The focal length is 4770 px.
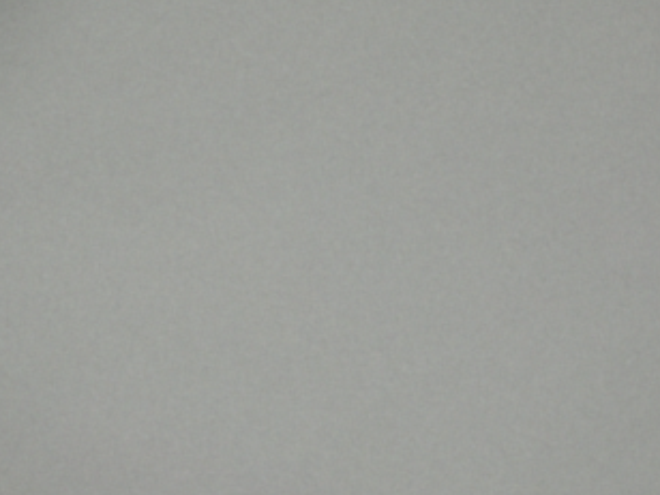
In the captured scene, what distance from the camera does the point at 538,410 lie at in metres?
0.56

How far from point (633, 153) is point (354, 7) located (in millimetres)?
41

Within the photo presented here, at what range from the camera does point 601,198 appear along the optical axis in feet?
1.91

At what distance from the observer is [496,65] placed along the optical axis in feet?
1.96

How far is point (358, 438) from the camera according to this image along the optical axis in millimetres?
548

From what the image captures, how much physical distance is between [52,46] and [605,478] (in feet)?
0.31

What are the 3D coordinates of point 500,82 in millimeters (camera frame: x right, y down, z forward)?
(21, -21, 596)

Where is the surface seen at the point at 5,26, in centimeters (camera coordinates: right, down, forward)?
(-4.0, -2.7, 59.2)

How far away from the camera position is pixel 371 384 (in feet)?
1.82

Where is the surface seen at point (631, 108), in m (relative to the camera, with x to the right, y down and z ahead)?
(0.038, -0.017, 0.596)

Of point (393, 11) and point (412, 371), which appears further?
point (393, 11)

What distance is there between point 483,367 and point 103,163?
5.4 centimetres

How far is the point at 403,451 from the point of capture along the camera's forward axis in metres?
0.55

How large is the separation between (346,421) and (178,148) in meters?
0.05

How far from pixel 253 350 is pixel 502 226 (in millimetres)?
39

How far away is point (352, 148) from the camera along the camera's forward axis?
1.915ft

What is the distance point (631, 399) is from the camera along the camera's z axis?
55.8 cm

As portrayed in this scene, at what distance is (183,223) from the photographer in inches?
22.44
